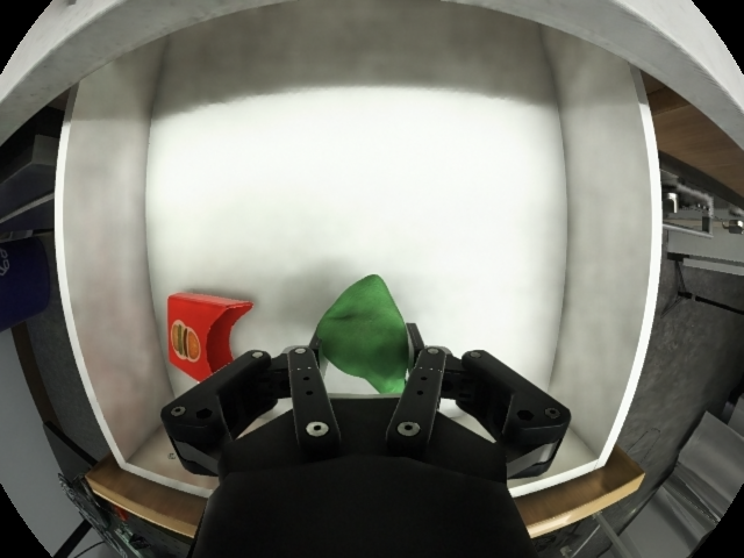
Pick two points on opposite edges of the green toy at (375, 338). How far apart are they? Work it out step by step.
True span: about 4.2 cm
Edges: (330, 361), (404, 324)
Span in pixels = sqrt((404 - 330)^2 + (361 - 324)^2) = 83 px
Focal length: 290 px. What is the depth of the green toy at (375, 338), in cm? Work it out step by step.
Depth = focal length * true span / span in pixels = 290 * 4.2 / 83 = 14.7 cm
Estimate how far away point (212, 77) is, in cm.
18.2
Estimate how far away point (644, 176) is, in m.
0.115
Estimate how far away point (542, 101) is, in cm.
18.9
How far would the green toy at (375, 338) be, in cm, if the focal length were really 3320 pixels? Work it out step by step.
Depth = focal length * true span / span in pixels = 3320 * 4.2 / 83 = 168.0 cm
